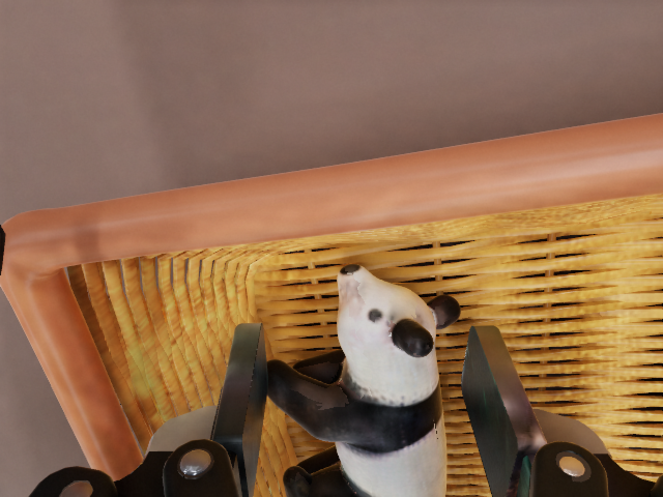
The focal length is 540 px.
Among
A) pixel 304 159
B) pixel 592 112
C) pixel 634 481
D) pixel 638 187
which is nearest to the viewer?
pixel 638 187

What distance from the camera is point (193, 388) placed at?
151mm

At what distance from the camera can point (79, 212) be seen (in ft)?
0.319

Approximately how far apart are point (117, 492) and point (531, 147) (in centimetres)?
8.8

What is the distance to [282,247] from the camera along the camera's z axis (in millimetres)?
155

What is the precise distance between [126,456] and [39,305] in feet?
0.147

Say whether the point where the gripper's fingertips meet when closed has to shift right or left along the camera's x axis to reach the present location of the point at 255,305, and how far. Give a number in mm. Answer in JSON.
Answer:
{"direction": "left", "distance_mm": 32}

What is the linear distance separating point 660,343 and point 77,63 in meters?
0.185

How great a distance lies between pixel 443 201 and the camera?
0.259ft

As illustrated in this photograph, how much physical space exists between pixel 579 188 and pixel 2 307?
0.728 ft

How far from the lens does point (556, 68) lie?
0.431ft

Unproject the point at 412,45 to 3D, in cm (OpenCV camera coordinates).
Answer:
(2.1, -5.1, 13.6)

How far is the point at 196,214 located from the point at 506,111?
0.291 ft

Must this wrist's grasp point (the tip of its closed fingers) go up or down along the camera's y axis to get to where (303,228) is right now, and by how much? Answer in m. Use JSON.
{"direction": "up", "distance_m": 0.029}

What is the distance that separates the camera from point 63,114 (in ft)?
0.552

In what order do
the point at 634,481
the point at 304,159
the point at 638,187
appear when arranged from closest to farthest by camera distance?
the point at 638,187, the point at 634,481, the point at 304,159

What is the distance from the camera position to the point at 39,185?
7.23 inches

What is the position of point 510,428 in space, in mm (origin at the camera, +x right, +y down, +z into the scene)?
(35, 36, 106)

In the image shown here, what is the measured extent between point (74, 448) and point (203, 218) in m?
0.216

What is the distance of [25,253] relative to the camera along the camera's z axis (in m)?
0.100

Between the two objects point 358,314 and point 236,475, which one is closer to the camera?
point 236,475

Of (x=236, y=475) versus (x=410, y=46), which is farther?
(x=410, y=46)

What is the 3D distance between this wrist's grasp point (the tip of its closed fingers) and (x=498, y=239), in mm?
47

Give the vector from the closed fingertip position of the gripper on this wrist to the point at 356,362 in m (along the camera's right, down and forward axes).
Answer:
(-0.001, 0.005, 0.001)

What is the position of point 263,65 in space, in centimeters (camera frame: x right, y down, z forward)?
(-1.9, -5.0, 14.7)

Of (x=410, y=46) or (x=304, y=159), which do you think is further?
(x=304, y=159)

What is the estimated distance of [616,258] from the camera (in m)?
0.141
